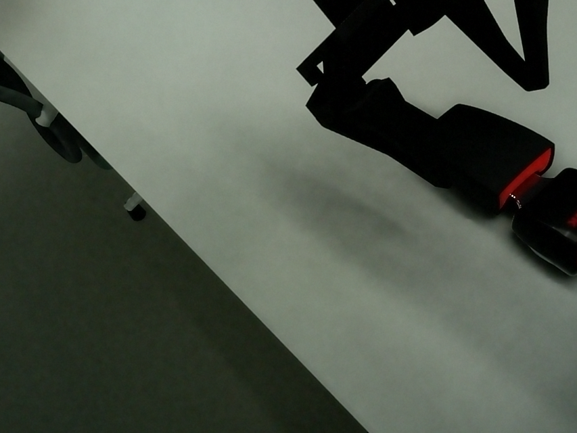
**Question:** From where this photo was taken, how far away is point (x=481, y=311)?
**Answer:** About 22.9 cm.

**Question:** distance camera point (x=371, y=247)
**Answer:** About 27.5 cm.

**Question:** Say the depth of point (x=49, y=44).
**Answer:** About 65.0 cm.

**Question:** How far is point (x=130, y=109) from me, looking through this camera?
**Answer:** About 47.5 cm.

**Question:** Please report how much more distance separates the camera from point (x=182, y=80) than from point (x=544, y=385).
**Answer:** About 25.2 cm.

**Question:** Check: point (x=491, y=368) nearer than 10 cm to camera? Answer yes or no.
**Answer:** No.

